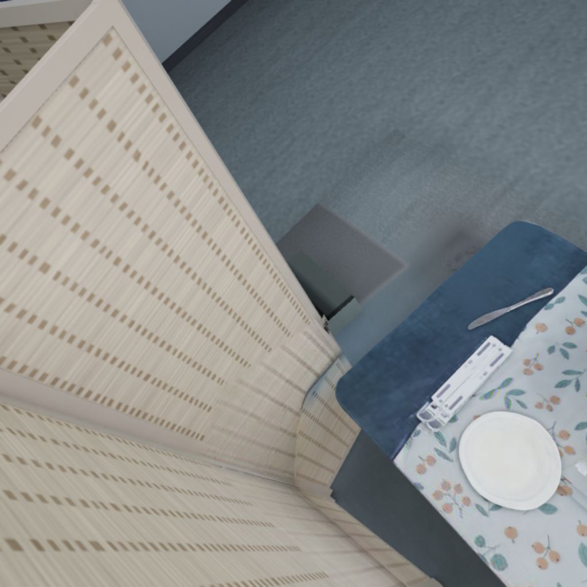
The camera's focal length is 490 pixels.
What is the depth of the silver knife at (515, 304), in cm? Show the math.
Real size ≈ 22.2 cm
Edge pixels: (468, 325), (553, 289)
Size in pixels = √((553 − 468)² + (325 − 289)²) = 92 px
Depth = focal length × real size / size in pixels = 490 × 22.2 / 92 = 118.2 cm
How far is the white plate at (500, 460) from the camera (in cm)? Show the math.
Real size ≈ 20.2 cm
Edge pixels: (495, 503), (524, 416)
Size in pixels = √((524 − 495)² + (503 − 416)²) = 92 px
Depth = focal length × real size / size in pixels = 490 × 20.2 / 92 = 107.6 cm
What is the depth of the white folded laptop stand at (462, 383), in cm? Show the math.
Real size ≈ 27.2 cm
Edge pixels: (426, 423), (501, 342)
Size in pixels = √((501 − 426)² + (423 − 342)²) = 110 px
Depth = focal length × real size / size in pixels = 490 × 27.2 / 110 = 121.2 cm
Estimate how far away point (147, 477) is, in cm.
76.0
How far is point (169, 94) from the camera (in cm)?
73.0
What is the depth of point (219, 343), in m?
1.042
